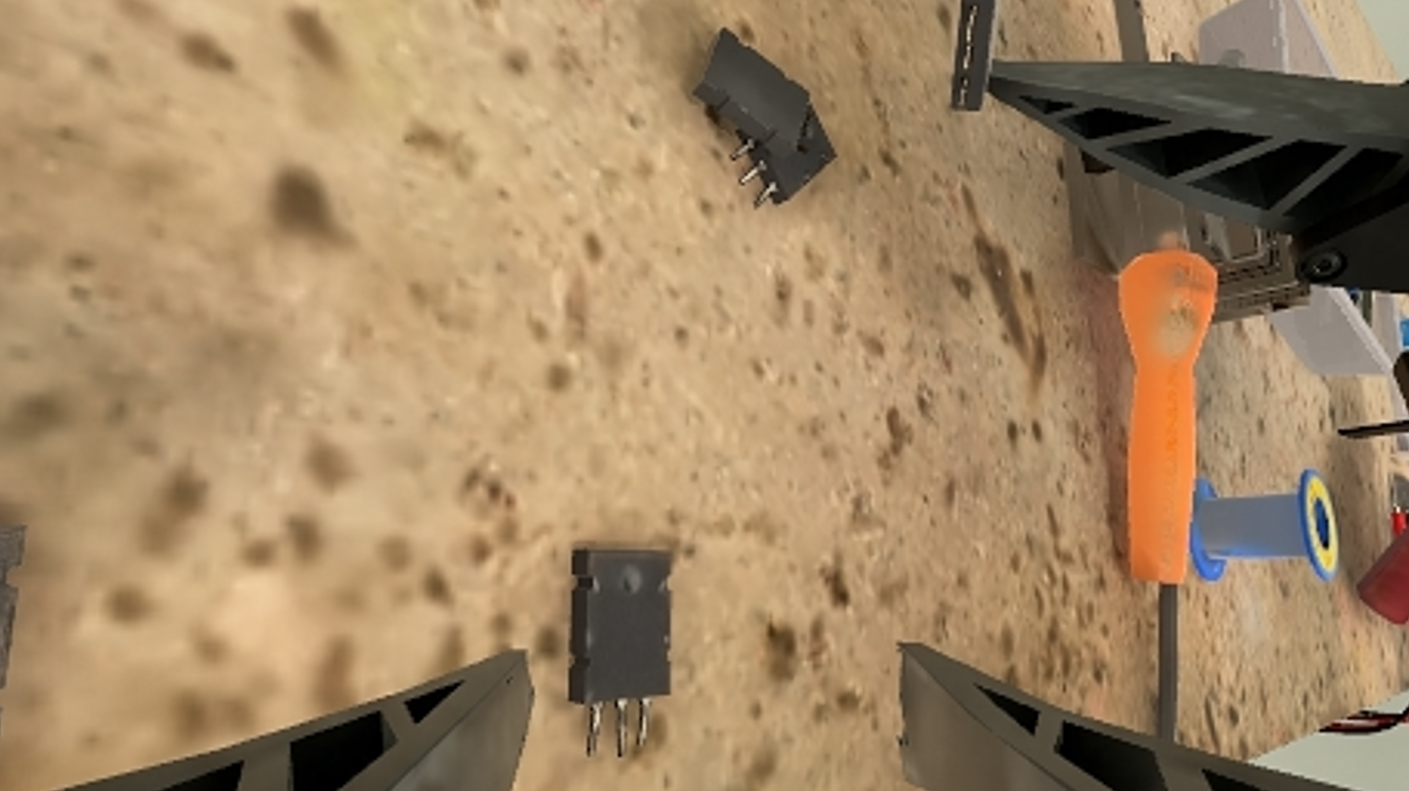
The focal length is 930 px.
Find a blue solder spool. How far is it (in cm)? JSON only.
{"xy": [1265, 539], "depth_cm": 35.7}
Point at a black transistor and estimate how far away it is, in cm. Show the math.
Position in the image: (607, 597)
Edge pixels: (619, 549), (619, 757)
Size in pixels = 757 - 549 = 208 px
Real size ~ 3.5 cm
Distance = focal length * real size / size in pixels = 930 * 3.5 / 208 = 15.6 cm
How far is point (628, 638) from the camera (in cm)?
16.2
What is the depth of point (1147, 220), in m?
0.325
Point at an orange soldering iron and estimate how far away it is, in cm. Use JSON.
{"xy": [1157, 465], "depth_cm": 31.1}
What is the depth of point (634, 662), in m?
0.162
